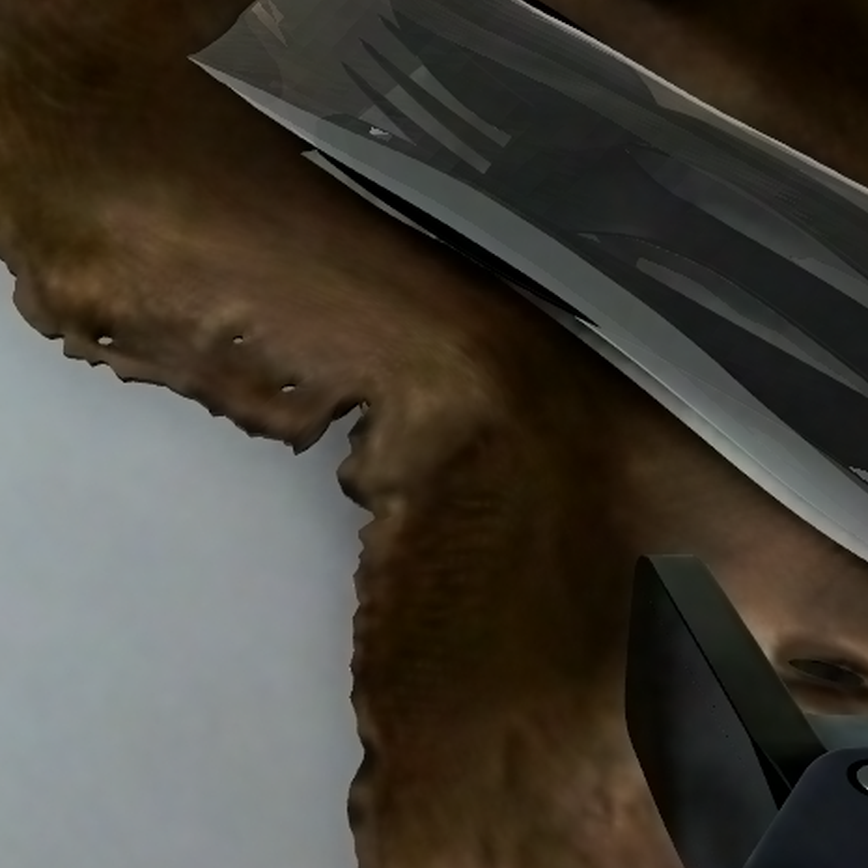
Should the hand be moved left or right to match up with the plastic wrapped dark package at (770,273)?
Right
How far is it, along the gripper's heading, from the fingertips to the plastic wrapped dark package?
Approx. 6.2 centimeters
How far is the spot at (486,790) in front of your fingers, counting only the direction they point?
Approx. 3.6 centimeters
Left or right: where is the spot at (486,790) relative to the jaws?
Right
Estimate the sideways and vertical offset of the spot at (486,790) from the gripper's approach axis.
Right 3.3 centimeters, down 5.2 centimeters
